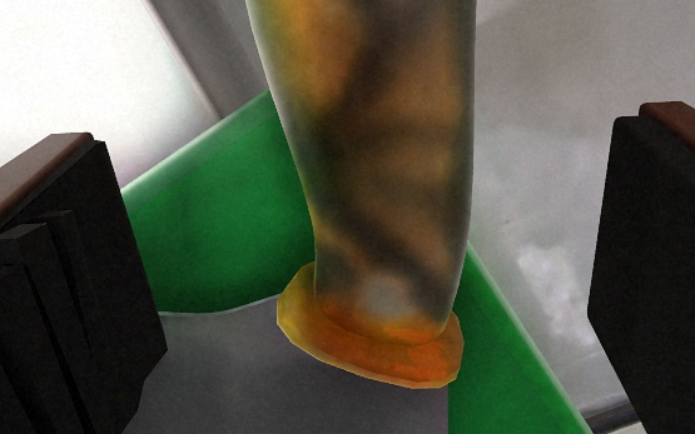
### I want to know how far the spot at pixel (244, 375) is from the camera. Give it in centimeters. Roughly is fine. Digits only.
10

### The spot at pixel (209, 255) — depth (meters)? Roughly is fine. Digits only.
0.10

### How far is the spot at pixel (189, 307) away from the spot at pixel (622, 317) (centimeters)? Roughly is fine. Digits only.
7

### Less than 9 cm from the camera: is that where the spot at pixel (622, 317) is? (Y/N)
Y

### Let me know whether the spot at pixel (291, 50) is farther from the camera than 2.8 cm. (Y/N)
Y

